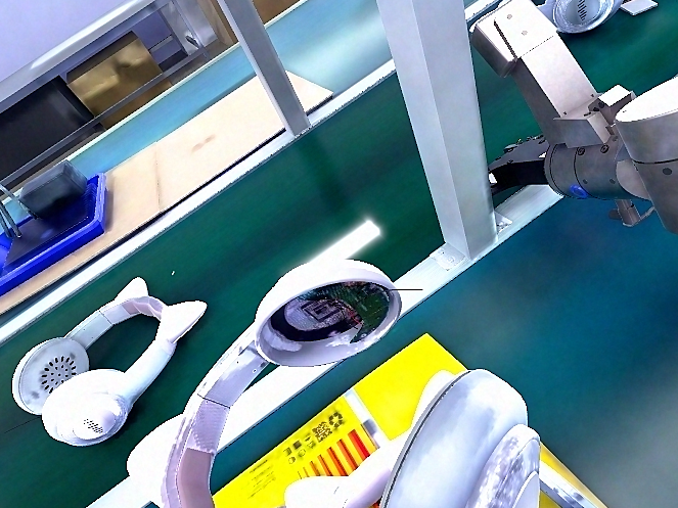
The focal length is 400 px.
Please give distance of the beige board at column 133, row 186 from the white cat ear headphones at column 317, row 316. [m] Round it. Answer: 0.74 meters
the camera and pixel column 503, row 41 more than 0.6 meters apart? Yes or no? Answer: No
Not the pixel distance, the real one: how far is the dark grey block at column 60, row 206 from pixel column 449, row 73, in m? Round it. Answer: 0.83 meters
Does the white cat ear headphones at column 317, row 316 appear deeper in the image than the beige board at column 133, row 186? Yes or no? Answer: No
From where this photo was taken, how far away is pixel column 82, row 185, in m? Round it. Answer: 0.80 meters
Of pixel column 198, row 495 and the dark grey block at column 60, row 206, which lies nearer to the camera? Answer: Pixel column 198, row 495
